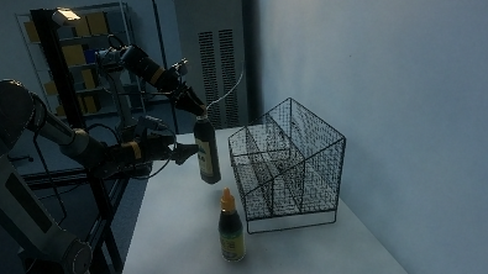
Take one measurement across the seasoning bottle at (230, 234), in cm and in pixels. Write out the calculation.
True size ≈ 5.3 cm
Opposite edges: (218, 236), (243, 233)
Apparent size = √((243 - 218)² + (236 - 233)²) = 25 px
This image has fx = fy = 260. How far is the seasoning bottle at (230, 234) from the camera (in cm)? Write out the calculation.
Distance = focal length · true size / apparent size = 260 · 5.3 / 25 = 55.1 cm
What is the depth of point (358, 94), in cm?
58.6
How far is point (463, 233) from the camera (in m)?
0.381
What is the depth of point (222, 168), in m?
0.966
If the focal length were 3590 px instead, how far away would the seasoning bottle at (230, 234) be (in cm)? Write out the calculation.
Distance = focal length · true size / apparent size = 3590 · 5.3 / 25 = 761.1 cm
